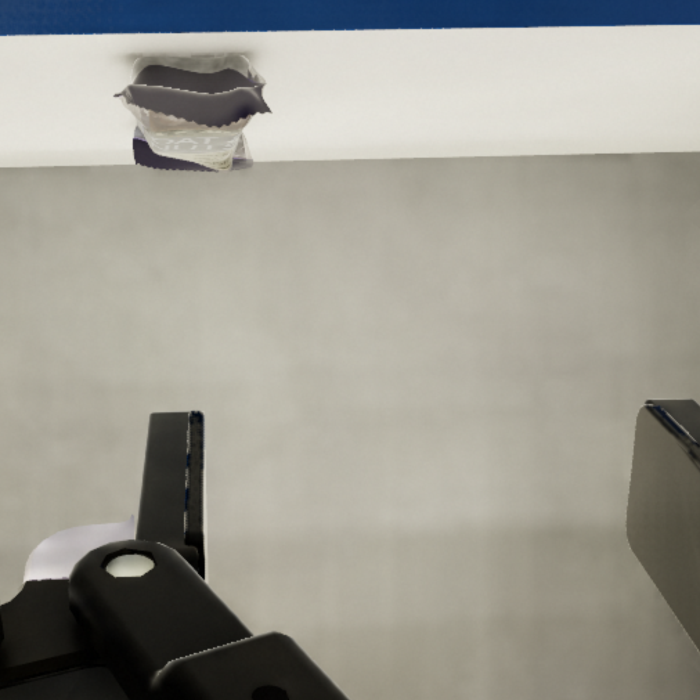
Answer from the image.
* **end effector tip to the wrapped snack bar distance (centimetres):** 17.4
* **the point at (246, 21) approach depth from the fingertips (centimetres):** 16.0
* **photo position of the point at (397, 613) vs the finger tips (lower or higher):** lower
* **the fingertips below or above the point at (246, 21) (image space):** below
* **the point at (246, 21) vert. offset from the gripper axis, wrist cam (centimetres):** 4.2 up
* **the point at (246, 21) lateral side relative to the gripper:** left
